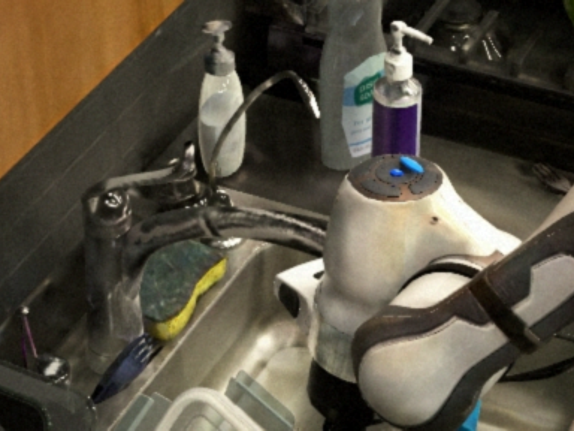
(1) Depth comparison between the tap spout at <239, 226> and point <81, 258>: which is farther?
Solution: Point <81, 258>.
(2) How far away from the viewer does point <517, 127> sit? [m]
Solution: 2.08 m.
(3) Would you say the faucet at <108, 205> is behind point <497, 65>, depth-wise, from the camera's view?
Solution: Nope.
(4) Tell me the distance from the camera to point <183, 262>. [m]
Solution: 1.90 m.
(5) point <531, 210> or point <332, 223> nearer to camera
Solution: Point <332, 223>.
(6) Need depth of point <60, 250> from the camera. [m]
Solution: 1.95 m.
(7) what's the real distance the tap spout at <239, 226> to the faucet at <108, 205>
[m]
Solution: 0.12 m.
(8) How far is it from point <81, 258> over to point <497, 65>? [m]
Solution: 0.48 m.
